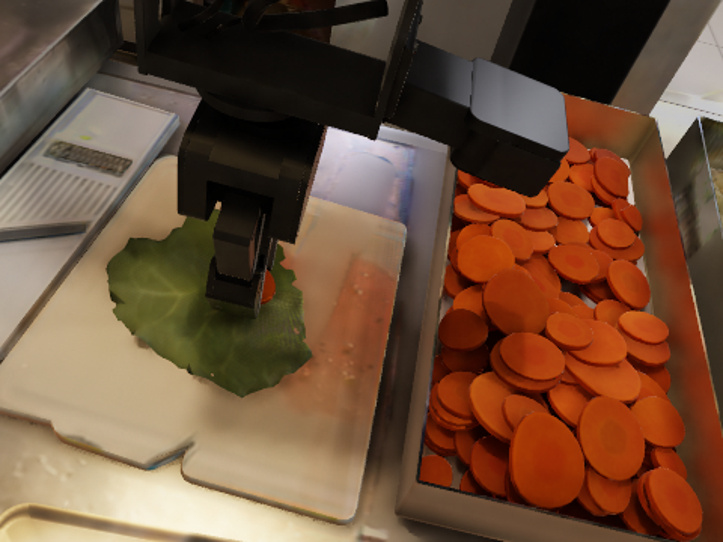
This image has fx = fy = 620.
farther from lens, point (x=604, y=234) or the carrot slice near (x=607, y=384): point (x=604, y=234)
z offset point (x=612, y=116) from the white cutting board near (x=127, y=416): 19.8 cm
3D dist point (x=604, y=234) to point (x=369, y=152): 19.3 cm
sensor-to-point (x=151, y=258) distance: 38.6 cm
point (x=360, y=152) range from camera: 49.9 cm
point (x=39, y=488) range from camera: 30.5 cm
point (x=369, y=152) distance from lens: 50.1 cm
